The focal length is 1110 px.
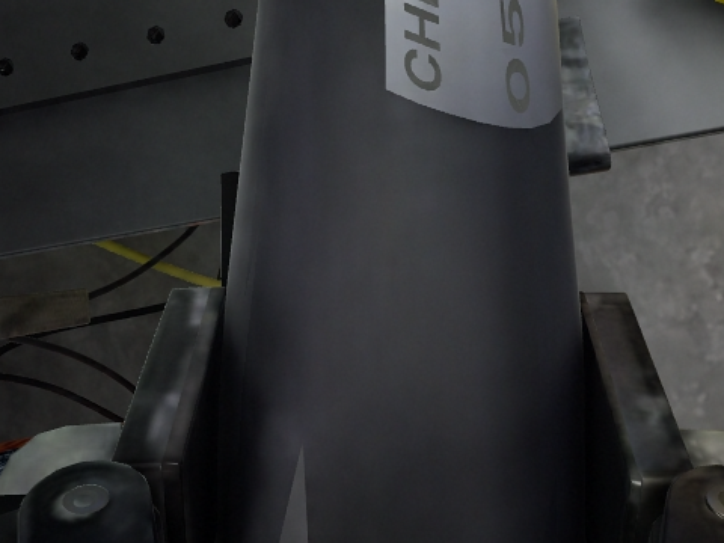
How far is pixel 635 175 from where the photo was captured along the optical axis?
41.78 inches

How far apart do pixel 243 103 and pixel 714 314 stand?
796 millimetres

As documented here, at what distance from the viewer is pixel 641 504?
10.7cm

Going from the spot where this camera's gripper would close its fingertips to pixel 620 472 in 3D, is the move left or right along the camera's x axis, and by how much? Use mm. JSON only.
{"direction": "right", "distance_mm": 21}

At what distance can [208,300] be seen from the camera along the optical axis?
0.135 metres

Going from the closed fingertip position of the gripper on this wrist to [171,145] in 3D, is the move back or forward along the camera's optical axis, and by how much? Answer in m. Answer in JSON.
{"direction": "forward", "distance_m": 0.214}

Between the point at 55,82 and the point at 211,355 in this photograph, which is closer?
the point at 211,355

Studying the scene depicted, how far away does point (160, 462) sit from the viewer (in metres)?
0.107

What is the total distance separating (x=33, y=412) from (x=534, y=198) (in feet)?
3.650

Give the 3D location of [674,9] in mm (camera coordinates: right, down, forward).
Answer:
(94, -79, 334)

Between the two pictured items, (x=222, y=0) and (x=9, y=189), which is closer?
(x=222, y=0)

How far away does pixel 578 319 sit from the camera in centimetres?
13.1

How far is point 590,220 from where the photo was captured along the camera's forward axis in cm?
106.9

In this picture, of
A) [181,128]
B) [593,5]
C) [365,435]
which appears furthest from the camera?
[181,128]

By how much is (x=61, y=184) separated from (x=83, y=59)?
0.042m

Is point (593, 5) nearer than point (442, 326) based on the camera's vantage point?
No

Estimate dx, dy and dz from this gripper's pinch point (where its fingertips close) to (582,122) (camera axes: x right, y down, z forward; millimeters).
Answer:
(62, -55, 191)

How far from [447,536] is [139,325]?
3.453 ft

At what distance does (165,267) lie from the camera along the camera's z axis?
1.104m

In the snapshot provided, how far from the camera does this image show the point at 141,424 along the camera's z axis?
113 millimetres

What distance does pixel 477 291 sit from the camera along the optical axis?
122mm

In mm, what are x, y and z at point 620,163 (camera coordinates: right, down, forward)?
(247, -103, 1063)

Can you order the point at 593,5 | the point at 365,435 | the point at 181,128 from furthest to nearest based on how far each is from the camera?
the point at 181,128 → the point at 593,5 → the point at 365,435

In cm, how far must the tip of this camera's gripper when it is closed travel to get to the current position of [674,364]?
96.4

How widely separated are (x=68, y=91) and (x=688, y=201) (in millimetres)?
808

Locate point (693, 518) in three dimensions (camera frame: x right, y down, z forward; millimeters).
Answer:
(29, 22, 97)

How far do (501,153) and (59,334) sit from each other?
1089 millimetres
